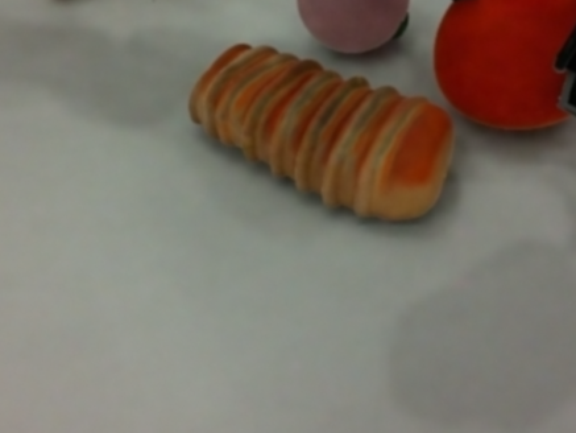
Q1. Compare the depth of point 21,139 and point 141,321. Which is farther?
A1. point 21,139

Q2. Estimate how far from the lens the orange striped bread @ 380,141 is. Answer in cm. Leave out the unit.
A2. 32

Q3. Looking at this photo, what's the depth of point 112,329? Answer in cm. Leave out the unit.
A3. 31

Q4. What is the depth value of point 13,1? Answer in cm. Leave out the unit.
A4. 51

